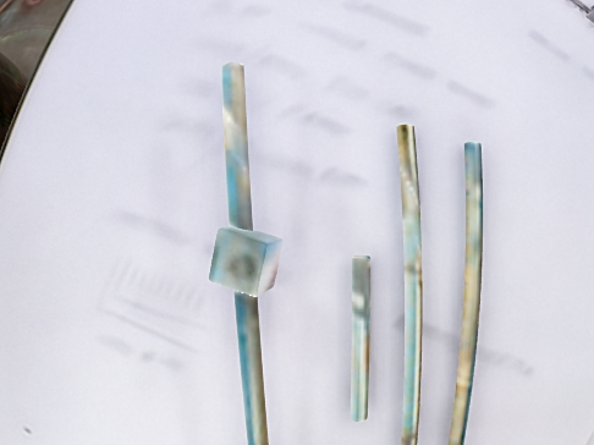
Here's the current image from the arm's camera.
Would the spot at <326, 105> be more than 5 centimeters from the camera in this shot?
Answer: Yes.
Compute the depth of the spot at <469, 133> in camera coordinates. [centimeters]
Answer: 11.7
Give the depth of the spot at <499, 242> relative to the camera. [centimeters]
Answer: 11.7
